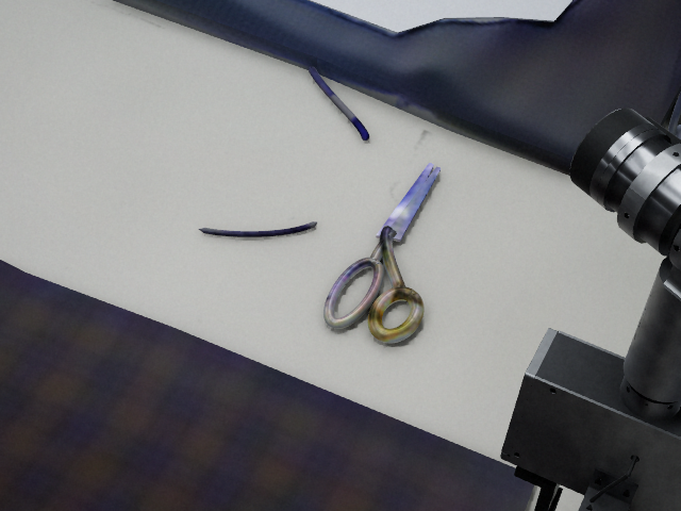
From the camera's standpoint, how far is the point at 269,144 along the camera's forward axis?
1293mm

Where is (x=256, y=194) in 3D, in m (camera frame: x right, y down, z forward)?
(-0.075, -0.055, 1.243)

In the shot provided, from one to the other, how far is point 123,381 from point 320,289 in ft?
0.634

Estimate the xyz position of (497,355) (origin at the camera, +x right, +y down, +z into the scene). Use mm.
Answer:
(129, 82, 1135)

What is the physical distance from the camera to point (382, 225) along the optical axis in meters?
1.230

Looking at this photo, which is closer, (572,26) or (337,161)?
(337,161)

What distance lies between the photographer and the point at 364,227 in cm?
122.6

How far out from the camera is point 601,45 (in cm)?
142.2

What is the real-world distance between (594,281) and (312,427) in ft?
1.003

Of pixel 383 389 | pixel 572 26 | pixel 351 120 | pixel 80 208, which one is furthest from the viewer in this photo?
pixel 572 26

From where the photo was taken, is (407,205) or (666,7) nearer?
(407,205)

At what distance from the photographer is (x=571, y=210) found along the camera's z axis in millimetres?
1268

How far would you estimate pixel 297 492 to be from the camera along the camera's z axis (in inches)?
39.85

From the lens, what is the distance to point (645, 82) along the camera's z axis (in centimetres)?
138.4

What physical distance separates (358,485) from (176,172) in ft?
1.226

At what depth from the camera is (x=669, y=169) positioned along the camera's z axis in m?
0.708

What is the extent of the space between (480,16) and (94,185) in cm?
45.7
